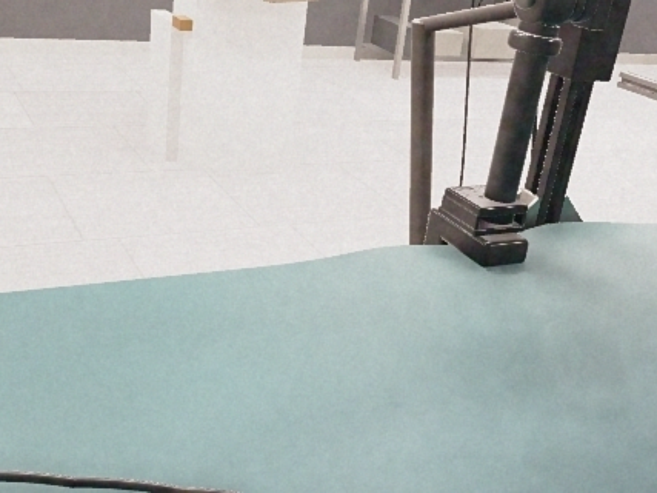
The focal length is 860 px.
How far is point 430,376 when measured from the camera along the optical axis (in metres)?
0.38

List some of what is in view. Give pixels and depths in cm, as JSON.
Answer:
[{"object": "black usb cable", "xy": [134, 484], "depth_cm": 28.4}]

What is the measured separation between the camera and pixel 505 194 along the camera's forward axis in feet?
1.66

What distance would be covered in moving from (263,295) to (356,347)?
0.208ft

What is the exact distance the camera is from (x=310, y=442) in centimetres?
32.8

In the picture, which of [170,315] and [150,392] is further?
[170,315]

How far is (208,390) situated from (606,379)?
0.18m

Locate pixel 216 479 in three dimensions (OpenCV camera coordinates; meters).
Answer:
(-0.040, 0.082, 0.302)

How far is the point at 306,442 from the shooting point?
32.8 cm

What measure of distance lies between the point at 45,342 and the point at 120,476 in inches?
3.82

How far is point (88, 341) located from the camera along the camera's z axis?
37.6cm

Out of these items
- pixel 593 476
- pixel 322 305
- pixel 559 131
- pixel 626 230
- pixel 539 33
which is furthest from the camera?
pixel 626 230

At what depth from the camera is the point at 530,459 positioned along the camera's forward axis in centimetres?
33.5

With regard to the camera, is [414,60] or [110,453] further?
[414,60]

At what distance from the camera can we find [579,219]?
581 mm

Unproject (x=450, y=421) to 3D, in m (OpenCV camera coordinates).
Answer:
(0.050, 0.072, 0.353)

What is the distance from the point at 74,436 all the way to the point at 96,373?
0.04 metres

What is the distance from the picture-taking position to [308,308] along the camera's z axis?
429 millimetres
